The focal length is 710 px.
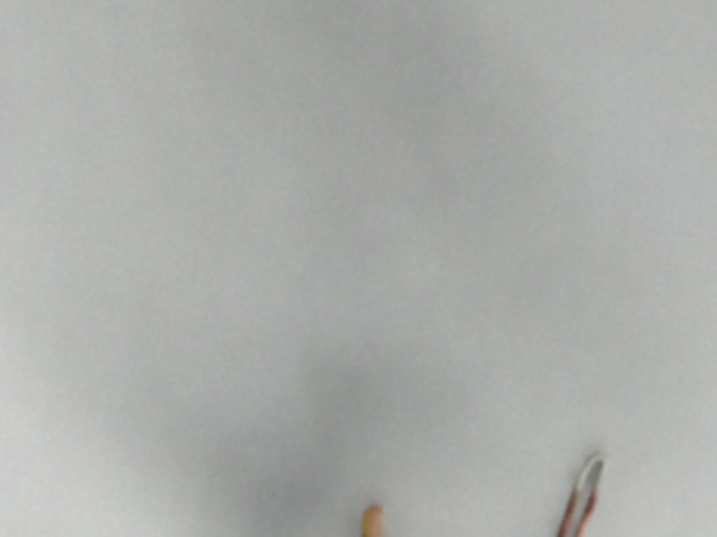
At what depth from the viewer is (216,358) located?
3.73 inches

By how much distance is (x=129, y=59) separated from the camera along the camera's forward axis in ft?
0.292

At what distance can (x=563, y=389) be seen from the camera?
0.303 ft

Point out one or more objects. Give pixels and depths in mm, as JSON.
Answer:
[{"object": "safety pin", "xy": [369, 522], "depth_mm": 95}]

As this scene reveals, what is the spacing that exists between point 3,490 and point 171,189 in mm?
58

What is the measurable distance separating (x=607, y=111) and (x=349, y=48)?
0.035m

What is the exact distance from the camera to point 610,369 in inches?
3.60

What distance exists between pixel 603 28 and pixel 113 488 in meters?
0.096

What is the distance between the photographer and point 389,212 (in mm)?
90

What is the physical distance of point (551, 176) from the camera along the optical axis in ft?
0.288

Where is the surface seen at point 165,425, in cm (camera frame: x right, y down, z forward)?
(-2.8, 2.3, 9.7)

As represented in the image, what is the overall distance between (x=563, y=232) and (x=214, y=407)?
53 mm

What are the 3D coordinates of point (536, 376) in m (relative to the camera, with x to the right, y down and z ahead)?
(0.024, 0.015, 0.092)

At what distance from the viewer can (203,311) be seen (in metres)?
0.094

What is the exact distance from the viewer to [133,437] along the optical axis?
0.097 metres
